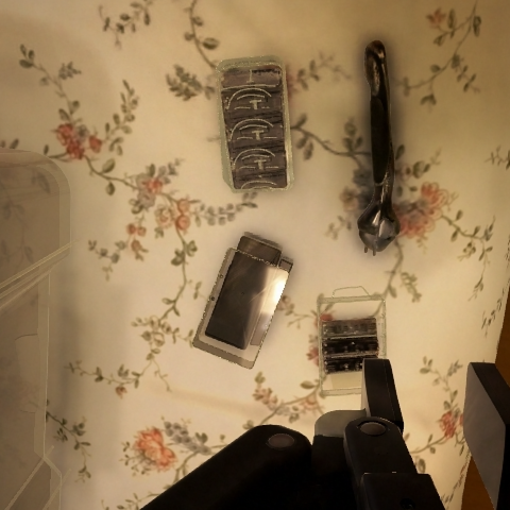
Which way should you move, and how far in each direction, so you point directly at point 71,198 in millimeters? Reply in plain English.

Move 198 mm to the left and 23 mm up.

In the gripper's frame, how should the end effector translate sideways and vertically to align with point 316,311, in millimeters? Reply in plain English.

To center point 316,311 on the tool axis, the gripper moves 35 mm to the left and 52 mm down.

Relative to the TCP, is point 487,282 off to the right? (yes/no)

yes

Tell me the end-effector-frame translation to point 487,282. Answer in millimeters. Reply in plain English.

The hand-frame displacement from the fingertips to point 487,282 is 88 mm to the right, 41 mm down and 269 mm forward.

